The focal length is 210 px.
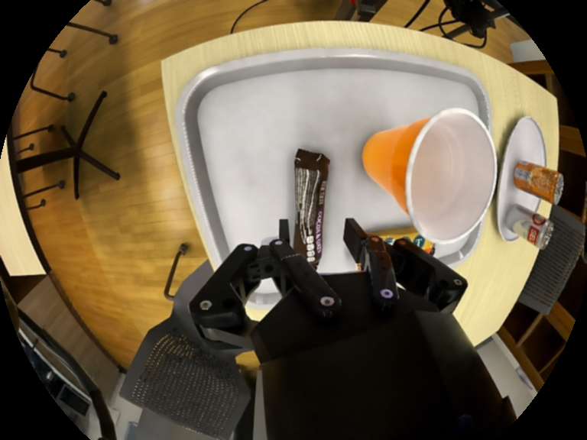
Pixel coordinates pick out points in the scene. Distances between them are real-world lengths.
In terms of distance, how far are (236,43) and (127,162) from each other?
109.3cm

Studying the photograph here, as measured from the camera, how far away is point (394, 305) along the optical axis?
0.071 meters

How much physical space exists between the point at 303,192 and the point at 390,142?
93mm

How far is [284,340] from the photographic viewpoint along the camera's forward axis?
63 mm

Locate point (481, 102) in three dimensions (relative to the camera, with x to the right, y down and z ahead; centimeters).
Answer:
(27.0, -16.8, 17.2)

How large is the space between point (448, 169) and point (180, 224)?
1.123 metres

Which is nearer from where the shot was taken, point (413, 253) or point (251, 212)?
point (413, 253)

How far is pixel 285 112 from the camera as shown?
0.189 metres

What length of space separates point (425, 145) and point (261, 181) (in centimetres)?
17.5

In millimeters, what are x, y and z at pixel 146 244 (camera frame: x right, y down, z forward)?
(-892, 151, 1026)

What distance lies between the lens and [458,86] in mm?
172

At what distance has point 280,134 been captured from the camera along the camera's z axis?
0.649 ft

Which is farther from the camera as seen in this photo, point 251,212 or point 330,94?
point 251,212

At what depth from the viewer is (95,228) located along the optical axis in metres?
0.966

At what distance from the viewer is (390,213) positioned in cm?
23.7

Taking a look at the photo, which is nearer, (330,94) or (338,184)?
(330,94)

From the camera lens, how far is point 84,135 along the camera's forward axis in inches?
26.82
